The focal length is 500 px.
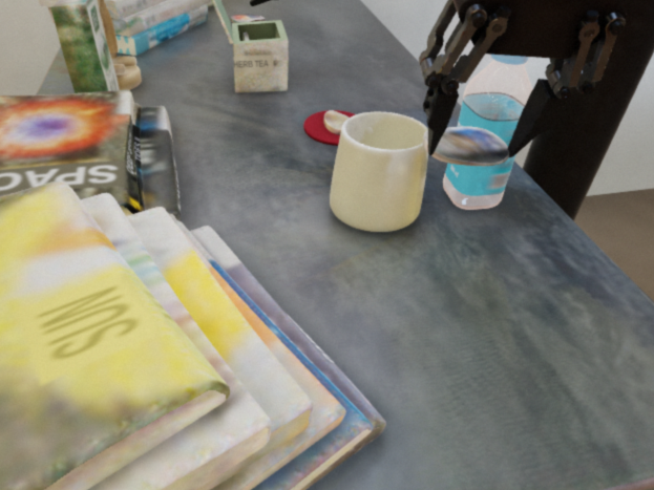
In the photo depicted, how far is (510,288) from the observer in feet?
1.426

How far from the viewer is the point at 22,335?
0.762 ft

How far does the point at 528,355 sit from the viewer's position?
1.247 feet

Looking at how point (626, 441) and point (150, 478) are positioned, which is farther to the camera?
point (626, 441)

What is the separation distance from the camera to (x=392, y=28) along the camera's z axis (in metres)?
1.306

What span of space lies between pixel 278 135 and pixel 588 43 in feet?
1.315

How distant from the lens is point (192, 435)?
21.9cm

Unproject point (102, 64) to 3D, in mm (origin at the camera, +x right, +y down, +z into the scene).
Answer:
(-268, -215, 590)

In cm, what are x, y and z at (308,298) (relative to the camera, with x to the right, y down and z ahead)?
(-1.6, 4.4, 41.2)

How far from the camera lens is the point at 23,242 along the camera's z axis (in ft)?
0.926

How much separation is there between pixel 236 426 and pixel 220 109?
1.716 feet

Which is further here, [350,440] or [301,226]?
[301,226]

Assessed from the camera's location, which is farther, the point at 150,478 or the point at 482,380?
the point at 482,380

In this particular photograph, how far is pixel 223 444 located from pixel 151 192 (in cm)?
31.5

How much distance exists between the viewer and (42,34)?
1.114 meters

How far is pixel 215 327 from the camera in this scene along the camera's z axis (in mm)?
290

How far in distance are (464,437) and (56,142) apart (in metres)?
0.452

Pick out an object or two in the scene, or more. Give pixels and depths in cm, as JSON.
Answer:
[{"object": "dark book", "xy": [138, 167], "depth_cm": 49.3}, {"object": "red round coaster", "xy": [315, 128], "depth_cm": 63.0}, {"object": "blurry multicoloured disc", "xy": [463, 142], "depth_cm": 37.3}, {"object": "cream mug", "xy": [385, 185], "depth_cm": 44.7}]
